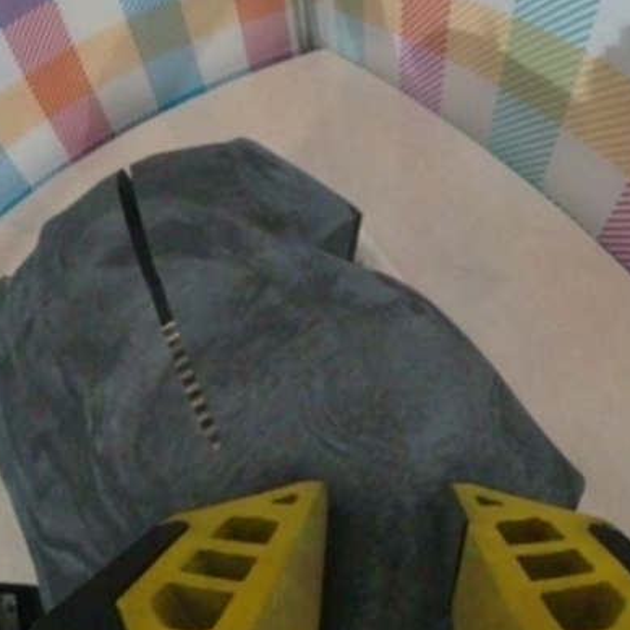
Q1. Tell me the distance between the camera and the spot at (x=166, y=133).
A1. About 54 cm from the camera.

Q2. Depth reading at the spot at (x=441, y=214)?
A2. It's about 38 cm away.

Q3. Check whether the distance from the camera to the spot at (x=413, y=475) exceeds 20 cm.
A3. no

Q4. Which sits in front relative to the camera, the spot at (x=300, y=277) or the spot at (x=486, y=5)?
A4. That would be the spot at (x=300, y=277).

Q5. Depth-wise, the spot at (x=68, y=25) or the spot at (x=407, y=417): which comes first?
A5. That's the spot at (x=407, y=417).

